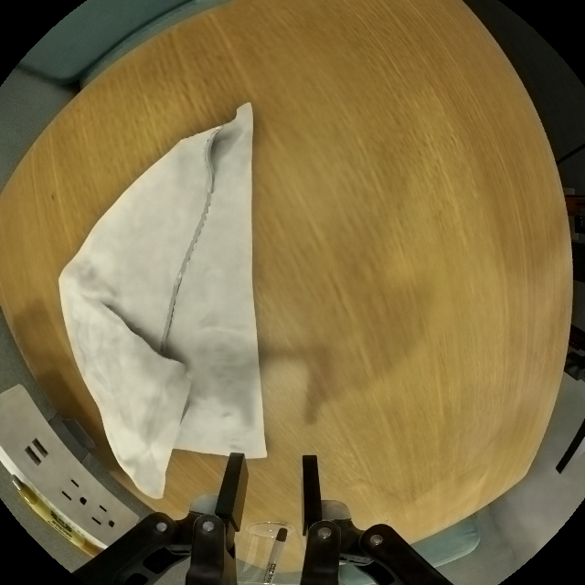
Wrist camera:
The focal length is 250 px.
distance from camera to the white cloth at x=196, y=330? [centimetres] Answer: 11.1
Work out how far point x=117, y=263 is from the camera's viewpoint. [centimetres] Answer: 9.9
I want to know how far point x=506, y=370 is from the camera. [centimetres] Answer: 12.9
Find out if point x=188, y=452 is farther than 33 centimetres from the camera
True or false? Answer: false
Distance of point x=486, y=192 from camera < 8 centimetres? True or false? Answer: false
